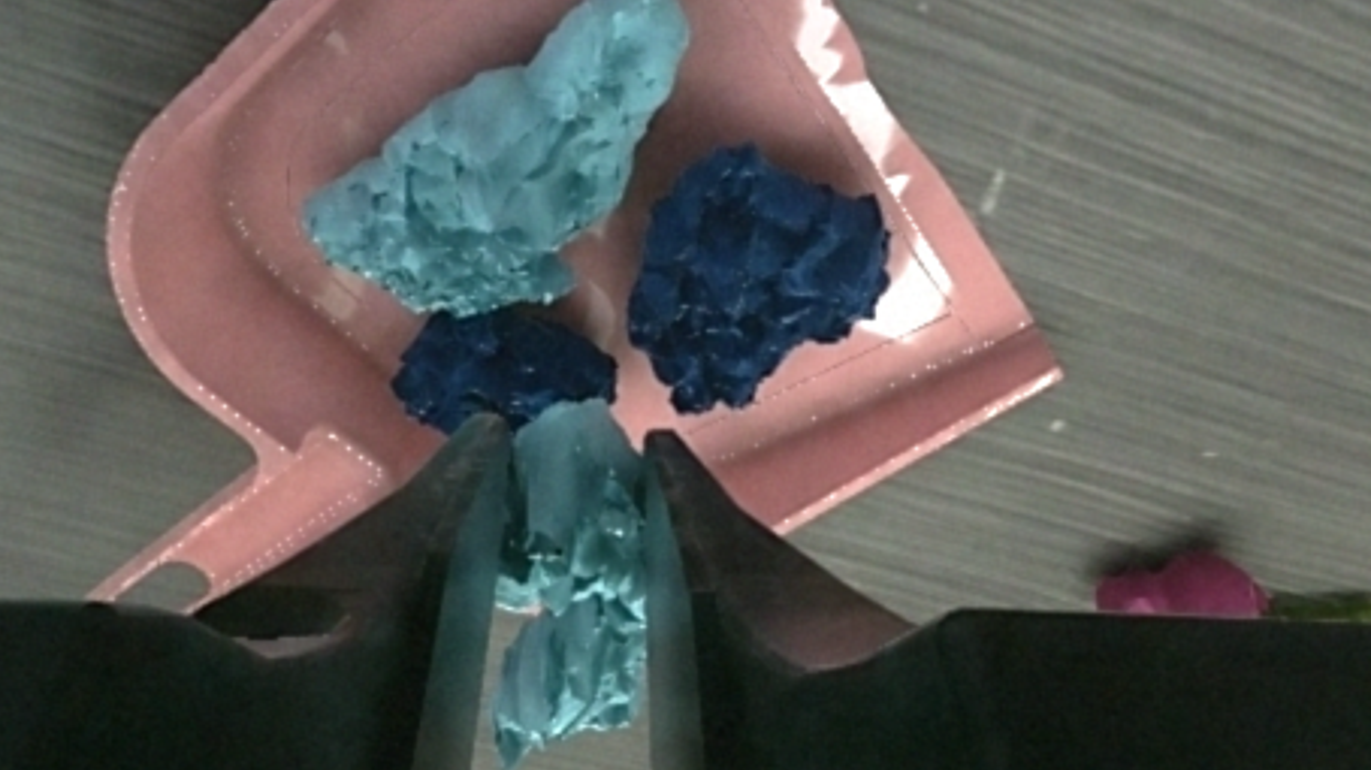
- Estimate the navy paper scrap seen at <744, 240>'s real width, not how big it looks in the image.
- 4.8 cm
